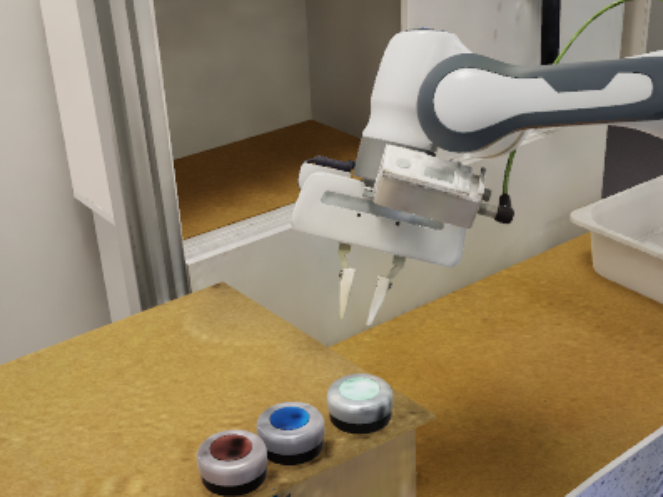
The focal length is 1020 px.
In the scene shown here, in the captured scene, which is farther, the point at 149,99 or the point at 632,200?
the point at 632,200

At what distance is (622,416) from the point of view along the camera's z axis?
4.814 feet

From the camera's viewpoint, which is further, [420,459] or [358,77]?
[358,77]

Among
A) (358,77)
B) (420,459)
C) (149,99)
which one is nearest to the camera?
(149,99)

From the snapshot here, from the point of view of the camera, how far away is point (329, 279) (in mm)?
1620

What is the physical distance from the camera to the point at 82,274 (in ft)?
5.900

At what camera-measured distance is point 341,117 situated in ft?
6.138

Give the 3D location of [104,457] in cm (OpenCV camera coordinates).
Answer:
(-24.8, 22.9, 109.2)

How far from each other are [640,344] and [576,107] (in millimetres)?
714

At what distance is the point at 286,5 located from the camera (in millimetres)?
1833

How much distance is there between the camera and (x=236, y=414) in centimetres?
115.3

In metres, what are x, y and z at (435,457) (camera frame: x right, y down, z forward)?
(0.142, 0.288, 1.401)

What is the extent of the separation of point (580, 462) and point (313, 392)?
42.0cm

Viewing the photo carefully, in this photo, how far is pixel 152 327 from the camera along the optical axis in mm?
1338

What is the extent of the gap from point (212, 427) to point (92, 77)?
1.539 ft

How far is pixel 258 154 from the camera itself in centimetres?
179.7

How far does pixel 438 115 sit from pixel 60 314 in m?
0.988
